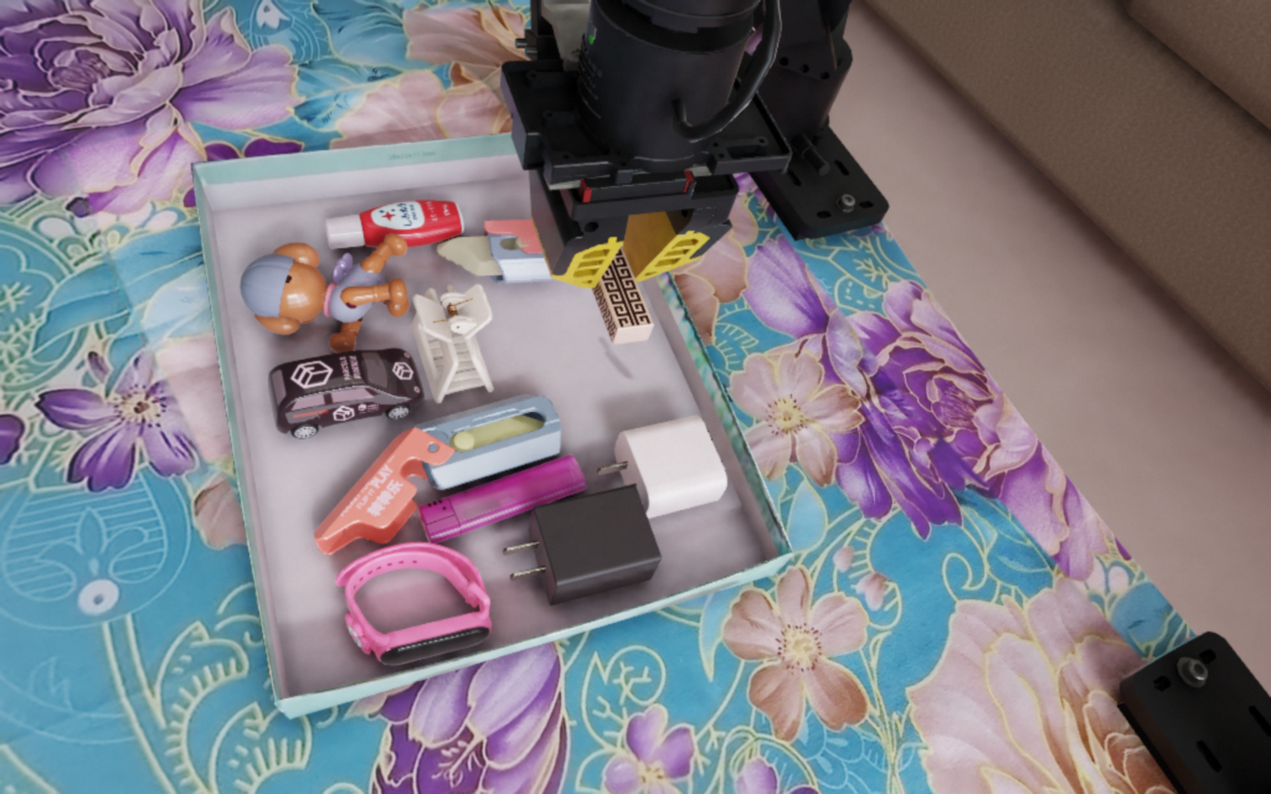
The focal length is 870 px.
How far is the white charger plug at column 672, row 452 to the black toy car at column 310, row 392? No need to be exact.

Roughly 17cm in a straight line.

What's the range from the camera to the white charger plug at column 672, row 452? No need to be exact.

43cm or so.

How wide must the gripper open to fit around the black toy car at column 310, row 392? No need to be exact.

Something like 3cm.

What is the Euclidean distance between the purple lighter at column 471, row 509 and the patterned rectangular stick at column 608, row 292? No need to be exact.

It's about 12cm.

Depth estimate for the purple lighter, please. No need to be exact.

41cm, roughly.

